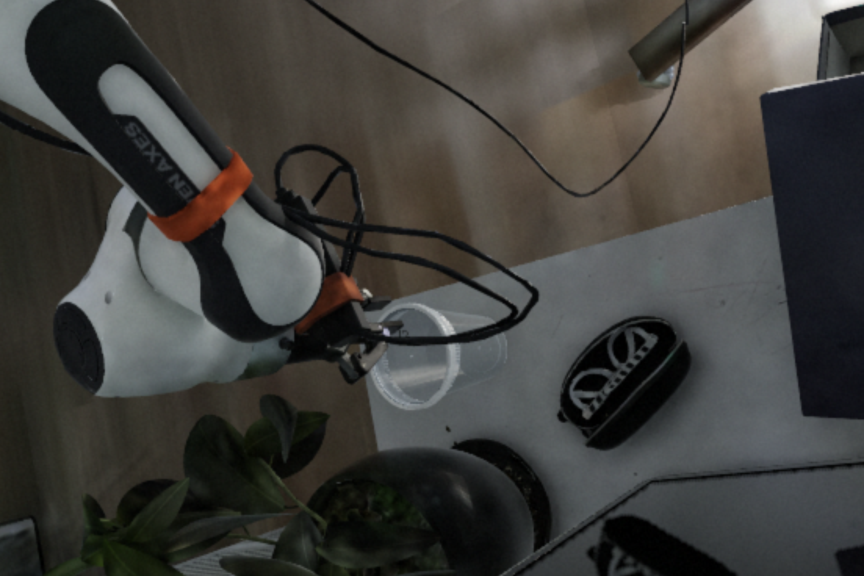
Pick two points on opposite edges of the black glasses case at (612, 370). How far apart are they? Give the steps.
Real size ~ 9.9 cm
Endpoints: (588, 345), (655, 413)
Size in pixels = sqrt((655 - 588)**2 + (413 - 345)**2) = 95 px
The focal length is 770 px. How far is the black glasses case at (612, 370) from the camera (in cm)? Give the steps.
Depth = focal length * real size / size in pixels = 770 * 9.9 / 95 = 80.2 cm
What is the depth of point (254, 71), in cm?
205.7
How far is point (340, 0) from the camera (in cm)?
187.7
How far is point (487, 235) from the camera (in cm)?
167.5
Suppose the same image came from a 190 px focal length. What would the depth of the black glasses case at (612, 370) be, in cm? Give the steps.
Depth = focal length * real size / size in pixels = 190 * 9.9 / 95 = 19.8 cm
